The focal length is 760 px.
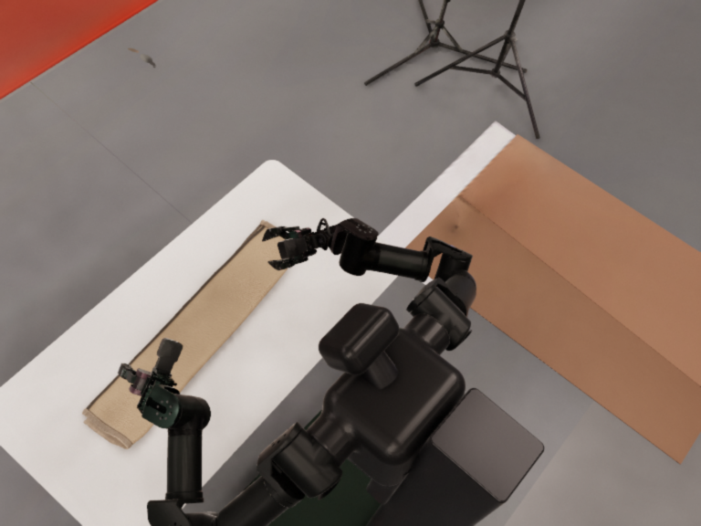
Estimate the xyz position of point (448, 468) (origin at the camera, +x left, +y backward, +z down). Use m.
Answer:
(-0.187, -1.452, 0.391)

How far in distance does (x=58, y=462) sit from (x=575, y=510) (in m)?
1.881

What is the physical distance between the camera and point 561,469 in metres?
2.949

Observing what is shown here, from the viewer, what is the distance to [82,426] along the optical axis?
2.043 m

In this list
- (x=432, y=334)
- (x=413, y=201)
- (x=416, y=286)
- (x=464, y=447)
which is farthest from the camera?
(x=413, y=201)

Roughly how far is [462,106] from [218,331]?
2113mm

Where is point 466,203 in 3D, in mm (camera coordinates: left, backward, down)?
(-538, -3528, -276)

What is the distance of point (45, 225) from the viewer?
3.238 m

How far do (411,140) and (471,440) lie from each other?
7.970ft

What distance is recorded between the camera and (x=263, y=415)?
211.7cm

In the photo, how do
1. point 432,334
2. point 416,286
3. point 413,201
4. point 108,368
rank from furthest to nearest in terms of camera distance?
point 413,201
point 416,286
point 108,368
point 432,334

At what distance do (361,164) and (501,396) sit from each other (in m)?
1.249

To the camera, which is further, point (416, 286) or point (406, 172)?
point (406, 172)

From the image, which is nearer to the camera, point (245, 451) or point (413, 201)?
point (245, 451)

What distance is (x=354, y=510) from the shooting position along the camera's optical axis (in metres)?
2.471

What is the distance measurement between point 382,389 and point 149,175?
220.0cm

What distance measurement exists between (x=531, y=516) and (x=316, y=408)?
90.1cm

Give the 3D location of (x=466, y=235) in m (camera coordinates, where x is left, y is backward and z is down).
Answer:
(-0.524, -3.440, -0.125)

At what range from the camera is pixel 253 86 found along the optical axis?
3.747 metres

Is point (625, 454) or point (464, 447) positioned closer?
point (464, 447)

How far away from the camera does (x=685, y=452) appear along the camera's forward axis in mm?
3034

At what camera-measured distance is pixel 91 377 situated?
2111 mm

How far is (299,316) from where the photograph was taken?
228.2 cm
